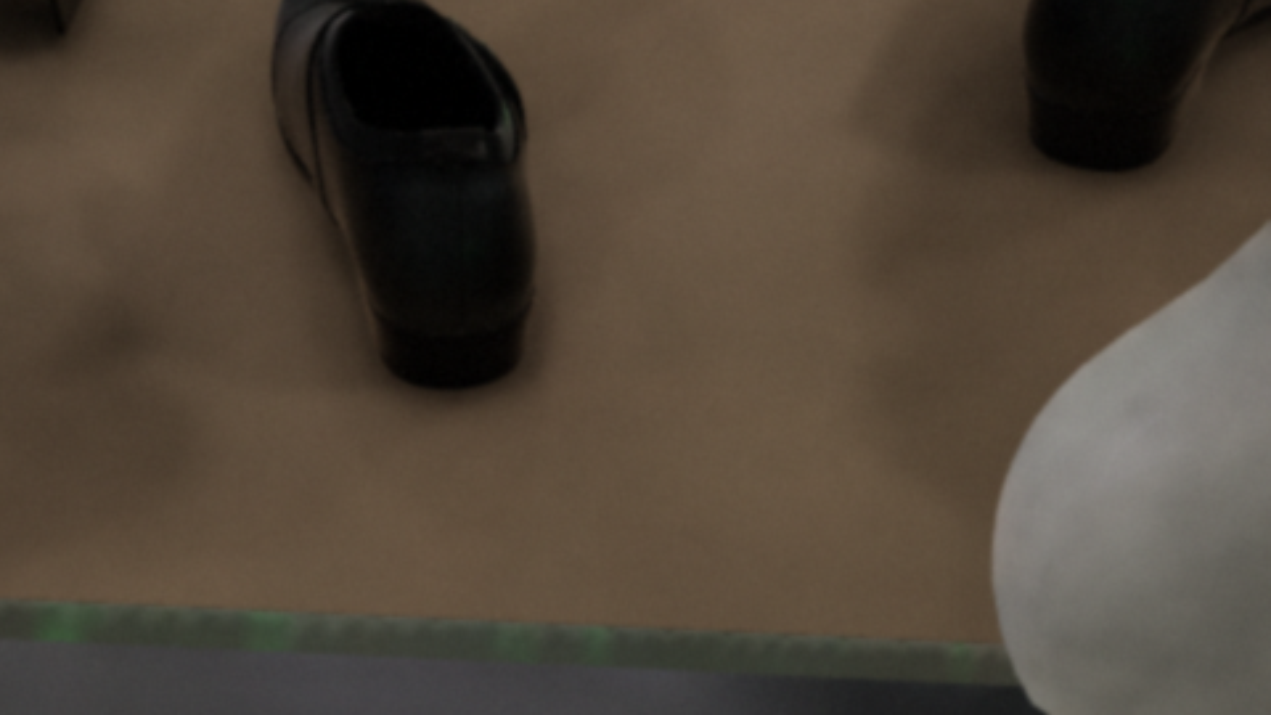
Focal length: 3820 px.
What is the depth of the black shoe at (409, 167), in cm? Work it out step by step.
Actual span ≈ 8.6 cm
Edge pixels: (323, 207), (523, 116)
Span in the image = sqrt((523 - 323)^2 + (207 - 116)^2) = 220 px
Distance from the camera = focal length * actual span / span in the image = 3820 * 8.6 / 220 = 149.3 cm
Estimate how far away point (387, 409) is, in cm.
143.5
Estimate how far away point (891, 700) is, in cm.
261.0
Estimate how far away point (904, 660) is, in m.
1.324
